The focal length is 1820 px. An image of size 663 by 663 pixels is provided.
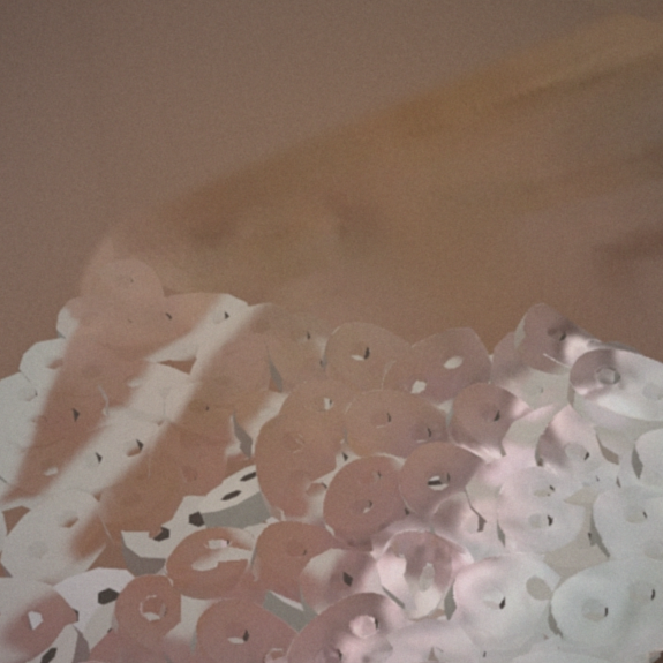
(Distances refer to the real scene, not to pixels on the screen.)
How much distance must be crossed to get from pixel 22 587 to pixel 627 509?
0.11 metres

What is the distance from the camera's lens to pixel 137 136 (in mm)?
386

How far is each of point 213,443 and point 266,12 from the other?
0.283ft

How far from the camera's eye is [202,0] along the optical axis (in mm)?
357

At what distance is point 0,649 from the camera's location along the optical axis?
1.093 feet

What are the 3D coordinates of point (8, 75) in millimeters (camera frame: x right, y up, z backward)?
(-64, 51, -360)

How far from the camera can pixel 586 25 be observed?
0.32 m

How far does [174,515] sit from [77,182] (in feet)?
0.27

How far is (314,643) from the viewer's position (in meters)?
0.30

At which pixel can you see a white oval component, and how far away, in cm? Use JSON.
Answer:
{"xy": [617, 387], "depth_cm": 32.8}

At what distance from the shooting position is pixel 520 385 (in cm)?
35.0

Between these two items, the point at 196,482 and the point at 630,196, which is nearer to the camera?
the point at 630,196

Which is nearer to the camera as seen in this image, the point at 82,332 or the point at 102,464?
the point at 102,464

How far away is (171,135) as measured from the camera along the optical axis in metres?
0.38

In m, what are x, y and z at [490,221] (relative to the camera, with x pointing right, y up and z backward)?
(0.031, 0.021, -0.353)

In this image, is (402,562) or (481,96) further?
(481,96)

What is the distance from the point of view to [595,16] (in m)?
0.32

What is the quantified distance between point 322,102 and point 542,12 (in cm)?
5.4
